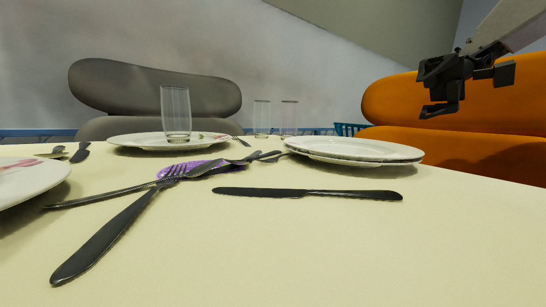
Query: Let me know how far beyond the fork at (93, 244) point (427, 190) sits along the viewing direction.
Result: 11.8 cm.
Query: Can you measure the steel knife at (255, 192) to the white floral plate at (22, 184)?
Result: 20.6 cm.
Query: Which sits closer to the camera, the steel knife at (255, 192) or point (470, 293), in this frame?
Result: Point (470, 293).
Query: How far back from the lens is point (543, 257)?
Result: 12.2 cm.
